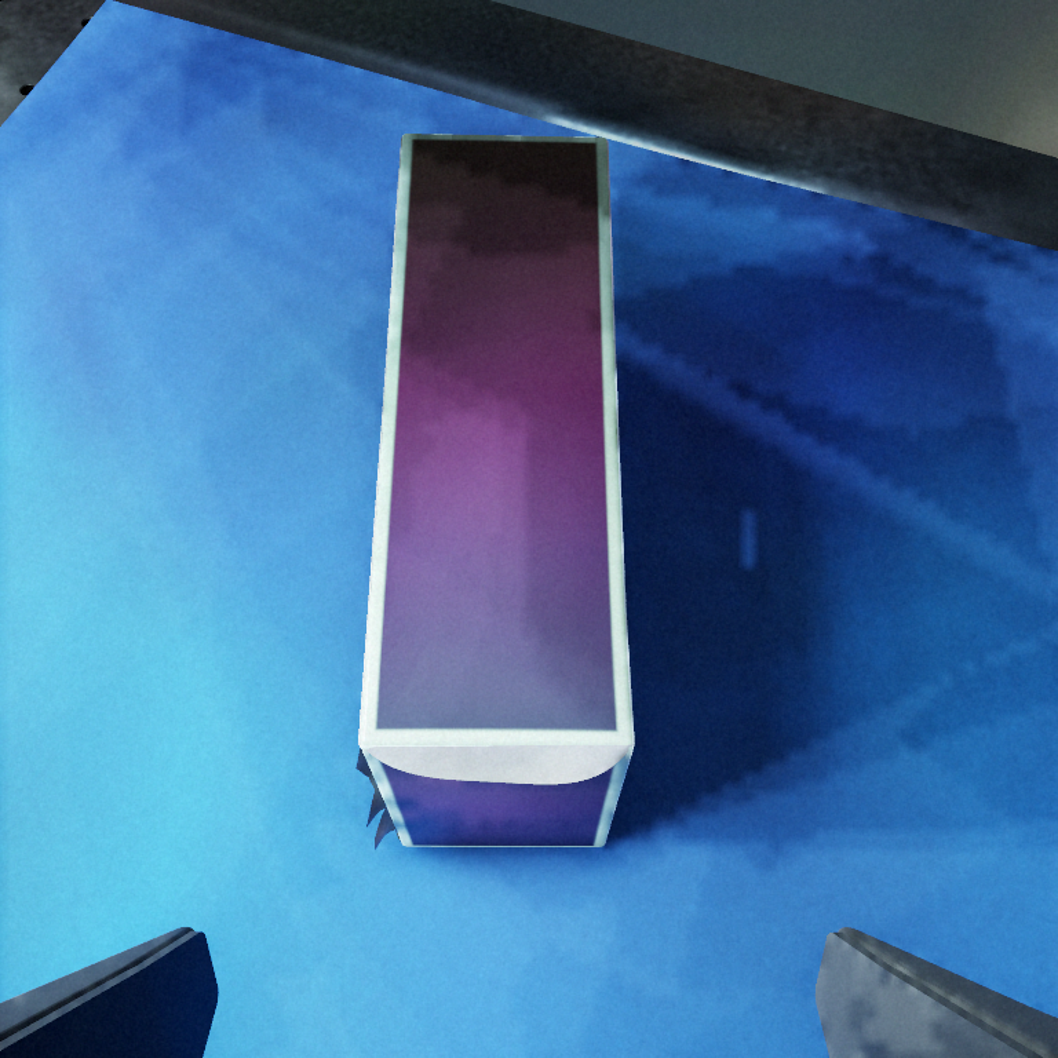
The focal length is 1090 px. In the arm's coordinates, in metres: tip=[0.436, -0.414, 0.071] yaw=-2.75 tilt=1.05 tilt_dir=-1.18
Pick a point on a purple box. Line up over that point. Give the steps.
Purple box: pixel (522, 681)
Spot straight below the gripper: (518, 1012)
Gap right in the image ≈ 0.001 m
Gap up in the image ≈ 0.036 m
Image right, in the arm's axes = (cos(yaw), sin(yaw)) = (cos(-2.75), sin(-2.75)) = (-0.924, -0.382)
Image up, in the arm's axes = (-sin(yaw), cos(yaw)) = (0.382, -0.924)
Move = gap right * image right + gap up * image up = 0.001 * (-0.924, -0.382) + 0.036 * (0.382, -0.924) = (0.013, -0.034) m
Target = tip + move = (0.436, -0.414) + (0.013, -0.034) = (0.449, -0.448) m
Length of the move = sqrt(0.013^2 + (-0.034)^2) = 0.036 m
Lined up to begin with (within 0.02 m)? 0.036 >= 0.02, so no
